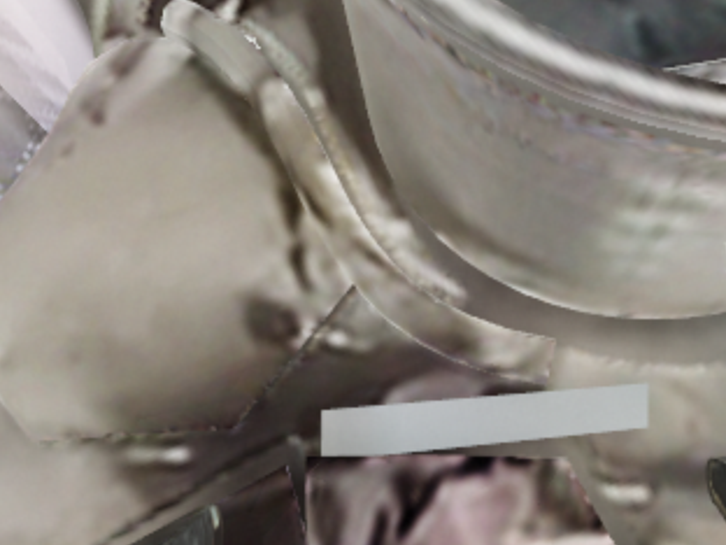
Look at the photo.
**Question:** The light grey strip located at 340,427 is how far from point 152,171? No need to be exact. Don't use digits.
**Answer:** Eight centimetres

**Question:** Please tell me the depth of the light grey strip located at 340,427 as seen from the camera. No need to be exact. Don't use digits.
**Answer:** Eighteen centimetres

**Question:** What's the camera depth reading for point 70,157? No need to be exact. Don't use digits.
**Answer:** Twenty centimetres

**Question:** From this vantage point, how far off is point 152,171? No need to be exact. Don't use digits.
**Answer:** Twenty centimetres

